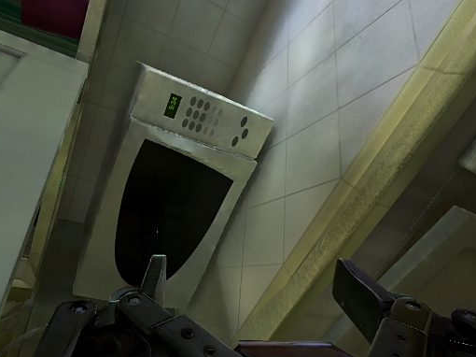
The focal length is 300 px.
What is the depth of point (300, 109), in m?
0.513
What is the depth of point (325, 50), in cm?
49.3
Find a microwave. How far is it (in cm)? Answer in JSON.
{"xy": [158, 189], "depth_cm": 52.9}
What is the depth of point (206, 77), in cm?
79.3
